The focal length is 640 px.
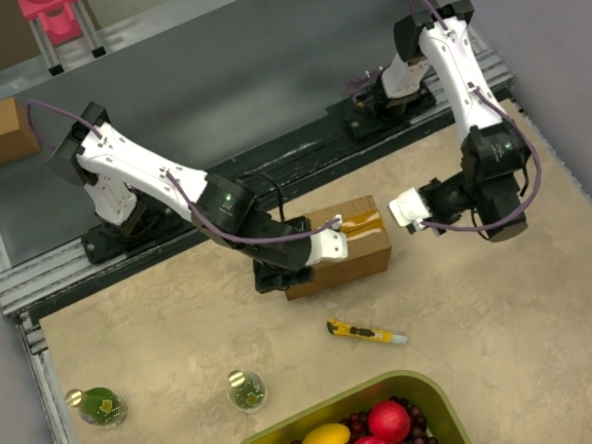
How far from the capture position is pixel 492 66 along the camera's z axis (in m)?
1.453

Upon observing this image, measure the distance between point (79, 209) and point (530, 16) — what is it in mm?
1013

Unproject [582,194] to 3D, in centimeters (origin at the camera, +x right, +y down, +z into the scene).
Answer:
(59.8, -5.7, 132.8)

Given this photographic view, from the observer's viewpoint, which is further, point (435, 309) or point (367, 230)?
point (435, 309)

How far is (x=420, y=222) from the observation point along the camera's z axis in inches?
35.70

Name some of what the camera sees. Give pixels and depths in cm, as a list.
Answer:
- green glass water bottle (106,402): 109.6 cm
- red fruit (380,418): 107.3 cm
- yellow utility knife (354,332): 121.5 cm

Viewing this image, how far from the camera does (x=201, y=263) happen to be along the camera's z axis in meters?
1.305

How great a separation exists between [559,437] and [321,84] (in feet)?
2.850

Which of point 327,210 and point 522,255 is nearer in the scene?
point 327,210

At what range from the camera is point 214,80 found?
1472 mm

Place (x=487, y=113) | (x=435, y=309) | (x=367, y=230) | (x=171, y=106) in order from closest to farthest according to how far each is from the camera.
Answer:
1. (x=487, y=113)
2. (x=367, y=230)
3. (x=435, y=309)
4. (x=171, y=106)

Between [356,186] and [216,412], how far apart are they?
0.537 metres

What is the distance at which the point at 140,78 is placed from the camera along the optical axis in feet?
4.879

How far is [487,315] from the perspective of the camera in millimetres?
1225

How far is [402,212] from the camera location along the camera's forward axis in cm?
93.5

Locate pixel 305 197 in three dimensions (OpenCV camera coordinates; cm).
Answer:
(2.1, -5.1, 134.8)

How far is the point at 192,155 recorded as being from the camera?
4.584 feet

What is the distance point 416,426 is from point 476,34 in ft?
2.937
